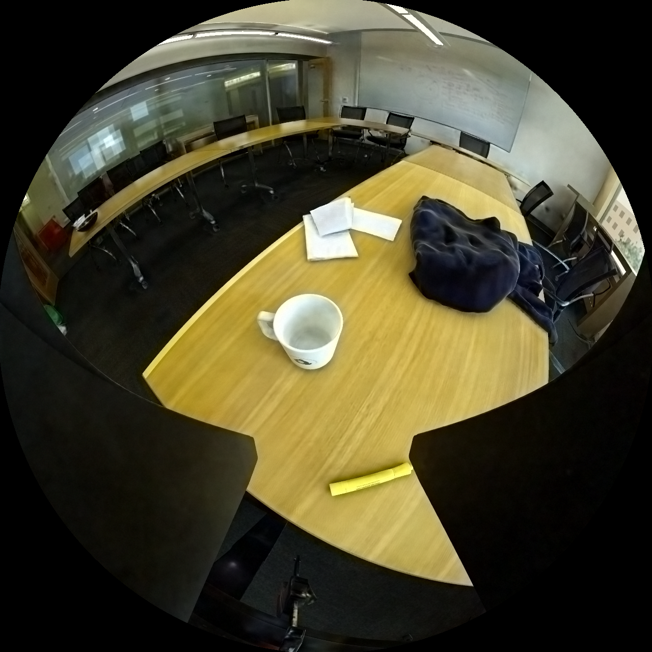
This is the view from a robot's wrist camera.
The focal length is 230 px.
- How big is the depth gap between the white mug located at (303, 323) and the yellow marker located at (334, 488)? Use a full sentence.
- The white mug located at (303, 323) sits deeper in the scene than the yellow marker located at (334, 488), by 12.8 cm.
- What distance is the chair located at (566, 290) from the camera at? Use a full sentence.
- The chair located at (566, 290) has a depth from the camera of 75.3 cm.
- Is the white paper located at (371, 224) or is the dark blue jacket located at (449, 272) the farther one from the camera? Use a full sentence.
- Comparing the white paper located at (371, 224) with the dark blue jacket located at (449, 272), the object at greater depth is the white paper.
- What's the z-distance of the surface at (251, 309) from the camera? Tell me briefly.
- The scene depth at the surface at (251, 309) is 42.5 cm.
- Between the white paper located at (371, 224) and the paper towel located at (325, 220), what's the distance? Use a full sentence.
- The straight-line distance between the white paper located at (371, 224) and the paper towel located at (325, 220) is 13.1 cm.
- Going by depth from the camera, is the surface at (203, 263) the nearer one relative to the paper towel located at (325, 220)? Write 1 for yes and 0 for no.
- 0
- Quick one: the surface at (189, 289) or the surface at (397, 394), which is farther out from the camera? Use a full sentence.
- In this photo, of the surface at (397, 394) and the surface at (189, 289), the more distant one is the surface at (189, 289).
